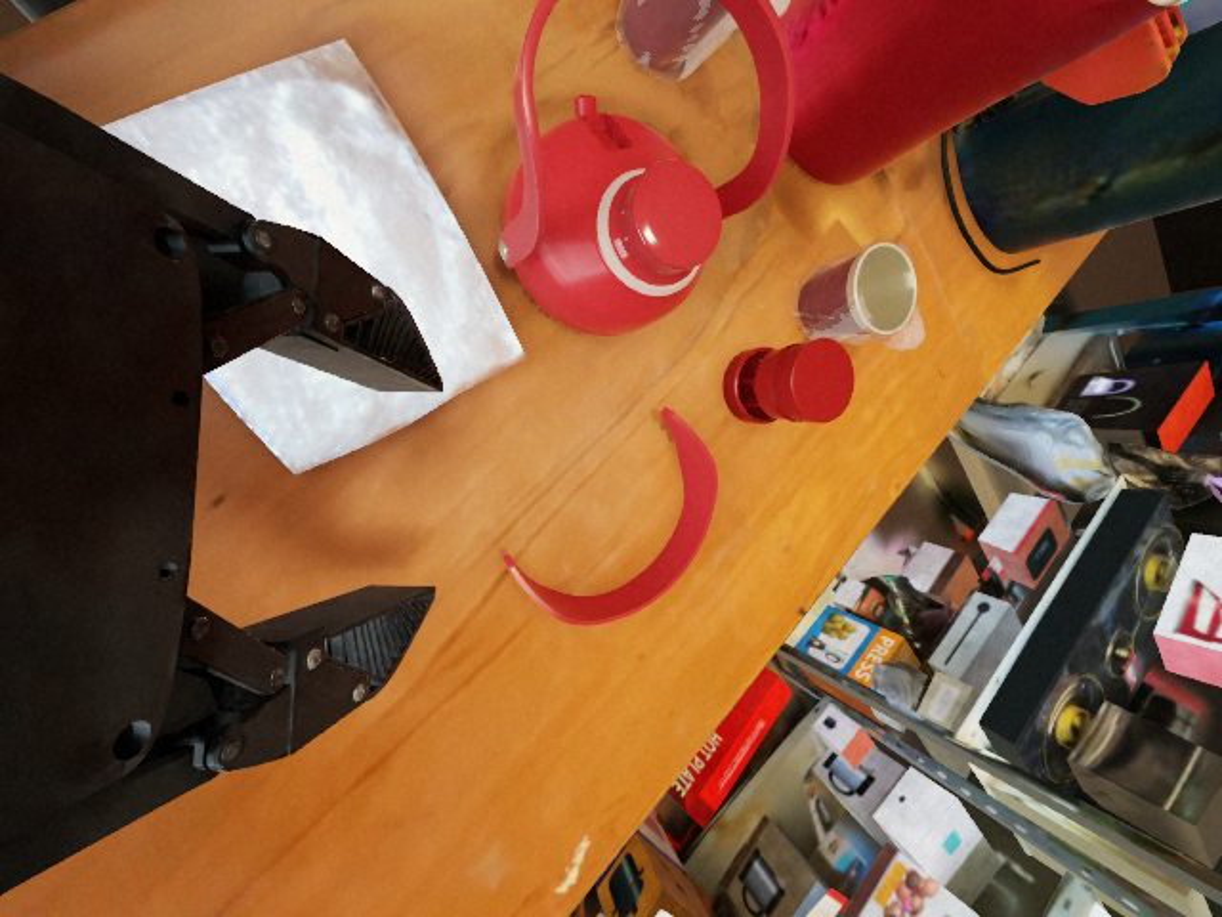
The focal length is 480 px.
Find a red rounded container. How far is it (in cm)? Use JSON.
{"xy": [552, 190], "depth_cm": 25.7}
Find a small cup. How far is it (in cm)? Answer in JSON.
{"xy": [850, 304], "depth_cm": 33.7}
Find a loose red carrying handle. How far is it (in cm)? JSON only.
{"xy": [697, 524], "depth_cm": 34.9}
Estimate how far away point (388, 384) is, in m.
0.172
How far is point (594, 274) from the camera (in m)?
0.261
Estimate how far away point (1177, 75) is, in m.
0.325
